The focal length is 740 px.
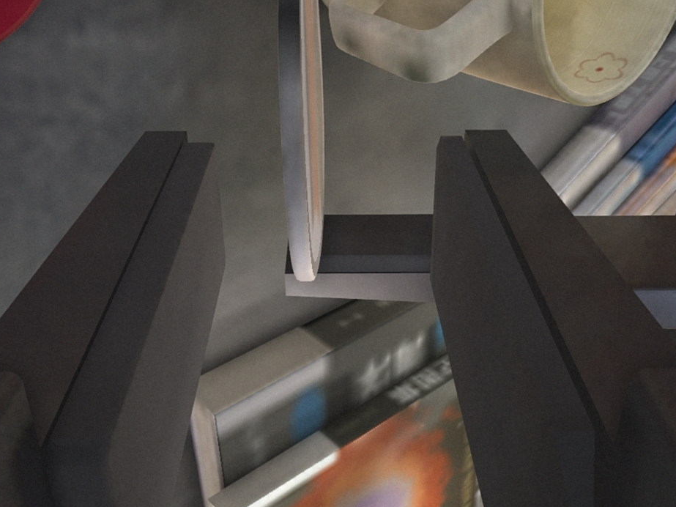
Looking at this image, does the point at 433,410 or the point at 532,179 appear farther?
the point at 433,410

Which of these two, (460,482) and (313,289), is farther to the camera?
(460,482)

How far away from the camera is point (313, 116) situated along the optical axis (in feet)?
0.331

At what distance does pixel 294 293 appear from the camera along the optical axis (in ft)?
0.386

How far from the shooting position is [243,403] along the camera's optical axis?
310 millimetres

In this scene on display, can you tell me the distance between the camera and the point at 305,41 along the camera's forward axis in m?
0.089

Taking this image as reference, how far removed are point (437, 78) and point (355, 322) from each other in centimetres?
17.6

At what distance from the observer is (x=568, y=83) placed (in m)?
0.251

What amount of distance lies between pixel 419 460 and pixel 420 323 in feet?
0.246

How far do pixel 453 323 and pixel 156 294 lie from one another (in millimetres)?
27

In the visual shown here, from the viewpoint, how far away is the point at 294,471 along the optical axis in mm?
328

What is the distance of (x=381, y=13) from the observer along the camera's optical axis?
0.256 meters

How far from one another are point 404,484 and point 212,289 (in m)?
0.344

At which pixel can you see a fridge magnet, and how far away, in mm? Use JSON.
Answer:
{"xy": [295, 21], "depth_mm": 79}

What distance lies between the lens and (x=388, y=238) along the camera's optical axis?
0.120 m

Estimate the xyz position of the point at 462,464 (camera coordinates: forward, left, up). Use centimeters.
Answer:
(42.2, -7.1, -12.0)

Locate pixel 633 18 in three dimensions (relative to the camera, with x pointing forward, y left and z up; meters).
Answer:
(0.261, -0.104, 0.082)
